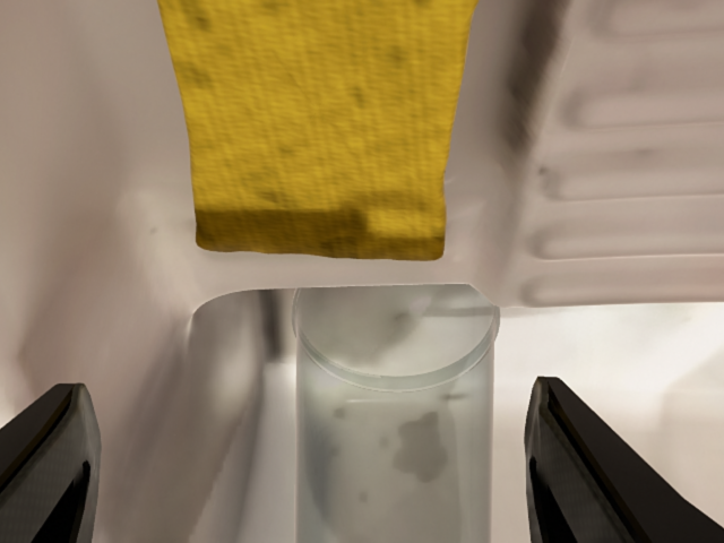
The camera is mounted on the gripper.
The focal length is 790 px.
- Estimate how far the spot at pixel (570, 287) lies from the spot at pixel (238, 214) in the physical scene. [millimeters] Say it as you would aloud.
- ninety-four millimetres
- What's the range from the camera to the spot at pixel (570, 287)? [millimeters] Say it as you would aloud.
- two hundred nineteen millimetres
- Let me know the depth of the spot at pixel (125, 182). [millimeters] Say it as you would aloud.
- two hundred four millimetres
- Let me know the depth of the spot at pixel (575, 203). [millimeters] Say it as you would aloud.
- one hundred ninety millimetres
- What's the straight distance from the spot at pixel (553, 190) over to the spot at pixel (500, 184)? [millimeters] Say it as you would aloud.
- eighteen millimetres
